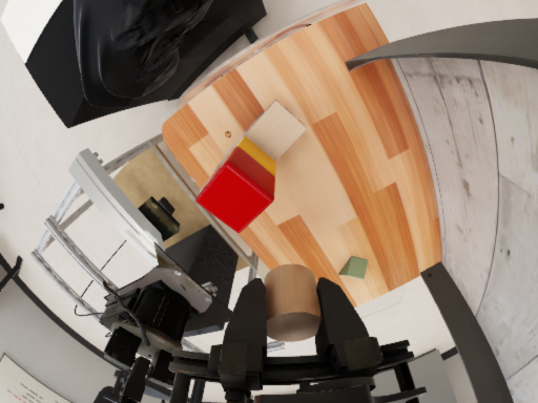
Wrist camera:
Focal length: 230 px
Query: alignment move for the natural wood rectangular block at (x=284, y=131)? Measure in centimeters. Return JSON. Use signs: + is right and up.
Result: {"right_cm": -0.1, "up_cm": 6.5}
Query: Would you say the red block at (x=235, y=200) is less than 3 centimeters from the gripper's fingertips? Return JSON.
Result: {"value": false}
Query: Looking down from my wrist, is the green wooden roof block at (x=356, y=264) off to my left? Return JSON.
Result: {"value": false}
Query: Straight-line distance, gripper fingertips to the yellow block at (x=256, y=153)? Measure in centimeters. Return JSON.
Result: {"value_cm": 8.5}
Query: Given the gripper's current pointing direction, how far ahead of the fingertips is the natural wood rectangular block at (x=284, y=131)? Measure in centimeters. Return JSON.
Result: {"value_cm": 8.0}
